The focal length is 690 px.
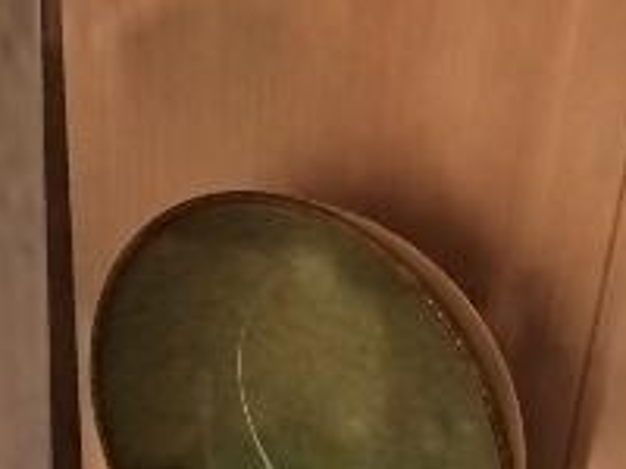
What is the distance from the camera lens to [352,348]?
0.31m

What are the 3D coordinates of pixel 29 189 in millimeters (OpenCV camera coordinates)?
(-155, -23, 498)

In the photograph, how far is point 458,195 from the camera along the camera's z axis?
0.28 m

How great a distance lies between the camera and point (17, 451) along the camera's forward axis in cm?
57.0

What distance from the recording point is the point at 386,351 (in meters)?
0.30

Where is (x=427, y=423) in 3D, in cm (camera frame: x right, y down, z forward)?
(5.0, 8.3, 29.5)

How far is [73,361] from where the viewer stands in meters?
0.54

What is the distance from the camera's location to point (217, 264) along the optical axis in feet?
1.09

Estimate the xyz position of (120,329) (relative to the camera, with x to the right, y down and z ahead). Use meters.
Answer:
(-0.074, 0.043, 0.336)

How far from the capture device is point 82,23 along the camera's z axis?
1.322ft

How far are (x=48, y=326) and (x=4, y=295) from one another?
4.0cm

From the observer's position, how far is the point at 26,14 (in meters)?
0.47

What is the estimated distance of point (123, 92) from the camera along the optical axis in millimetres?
395
